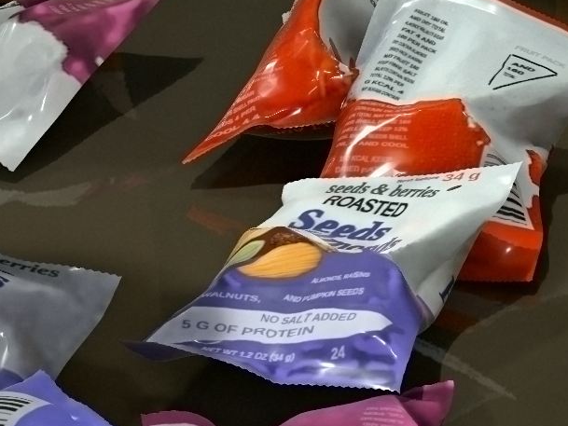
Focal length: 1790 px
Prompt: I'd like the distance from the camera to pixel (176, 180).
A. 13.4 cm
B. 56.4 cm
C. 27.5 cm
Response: B. 56.4 cm

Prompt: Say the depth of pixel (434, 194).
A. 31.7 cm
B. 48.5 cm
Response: B. 48.5 cm

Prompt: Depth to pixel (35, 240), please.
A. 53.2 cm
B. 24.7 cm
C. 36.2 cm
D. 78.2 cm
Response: A. 53.2 cm

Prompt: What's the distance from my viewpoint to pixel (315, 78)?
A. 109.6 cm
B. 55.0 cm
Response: B. 55.0 cm

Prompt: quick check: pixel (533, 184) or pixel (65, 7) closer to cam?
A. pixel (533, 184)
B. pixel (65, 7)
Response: A. pixel (533, 184)

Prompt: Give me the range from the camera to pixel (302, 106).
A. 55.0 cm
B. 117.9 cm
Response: A. 55.0 cm

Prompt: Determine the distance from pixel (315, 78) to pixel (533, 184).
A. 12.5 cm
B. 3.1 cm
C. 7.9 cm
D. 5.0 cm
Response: C. 7.9 cm

